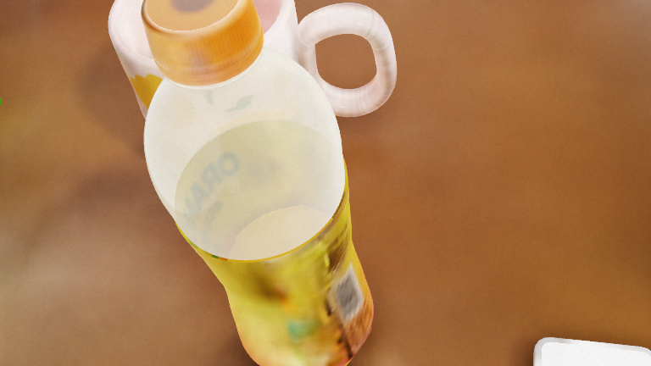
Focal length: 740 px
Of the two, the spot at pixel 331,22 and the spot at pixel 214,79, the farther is the spot at pixel 331,22.
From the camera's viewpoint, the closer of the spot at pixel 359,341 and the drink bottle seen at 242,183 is the drink bottle seen at 242,183.
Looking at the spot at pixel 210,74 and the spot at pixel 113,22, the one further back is the spot at pixel 113,22.
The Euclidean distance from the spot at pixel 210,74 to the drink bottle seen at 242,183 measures 3.6 cm.
